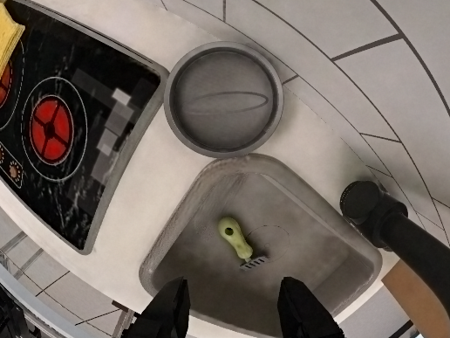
Q1. Lateral offset direction of point column 96, row 96 relative to the TCP: left or right?
A1. Left

Q2. I need to center on point column 158, row 103. Shift left or right?
A2. Left

Q3. After a 0.05 m push forward along its pointing axis, is the end effector still shy of point column 158, row 103?
A3. No

Q4. Quick one: depth of point column 96, row 96 (m)?
A4. 0.123 m

Q5. distance from fingertips to point column 143, row 282 (m)?
A5. 0.113 m

Q6. Which way in the onboard image, up or down, gets the tool pointing at point column 96, row 96?
A6. Up

